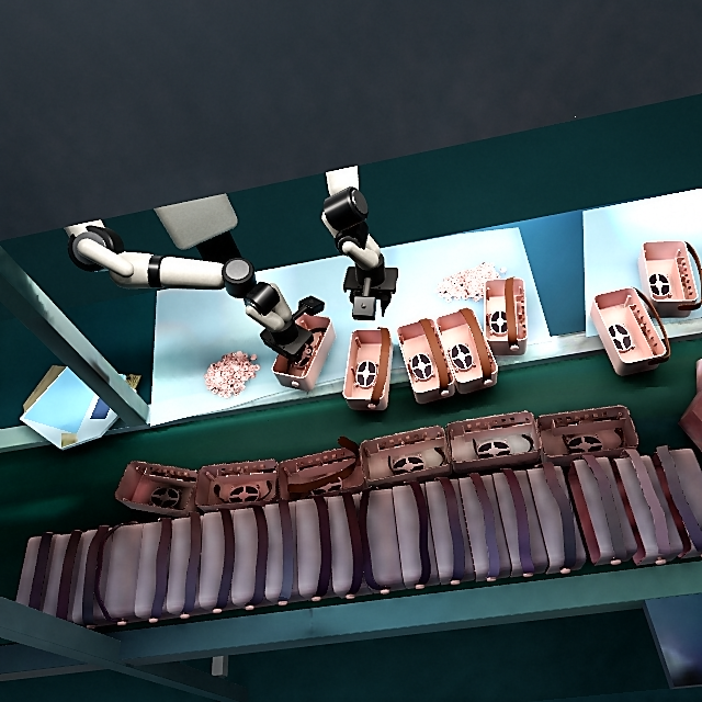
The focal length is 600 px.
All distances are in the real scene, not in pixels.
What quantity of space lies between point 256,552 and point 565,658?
0.99 meters

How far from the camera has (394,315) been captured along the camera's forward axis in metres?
1.41

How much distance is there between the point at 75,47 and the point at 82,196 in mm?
237

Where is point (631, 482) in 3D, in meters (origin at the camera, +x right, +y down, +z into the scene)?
(0.479, 0.224, 1.024)

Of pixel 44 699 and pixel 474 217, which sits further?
pixel 474 217

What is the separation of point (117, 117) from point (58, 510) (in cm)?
89.0

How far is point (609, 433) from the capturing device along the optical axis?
1.16 m

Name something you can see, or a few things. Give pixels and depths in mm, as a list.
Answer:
- pink box (666, 283): 1287 mm
- standing box (595, 480): 1037 mm
- grey post (58, 327): 1086 mm

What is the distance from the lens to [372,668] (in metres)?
1.65

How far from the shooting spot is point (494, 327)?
1313mm

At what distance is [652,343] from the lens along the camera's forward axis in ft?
3.96

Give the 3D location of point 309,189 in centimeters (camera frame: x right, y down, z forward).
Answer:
(-20.1, -78.9, 292.0)

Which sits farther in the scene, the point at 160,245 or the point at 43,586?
the point at 160,245

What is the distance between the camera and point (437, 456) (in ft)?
3.94

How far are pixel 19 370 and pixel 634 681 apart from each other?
69.45 inches

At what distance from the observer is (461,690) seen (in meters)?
1.58

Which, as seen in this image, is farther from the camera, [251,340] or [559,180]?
[559,180]

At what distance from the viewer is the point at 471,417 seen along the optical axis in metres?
1.24
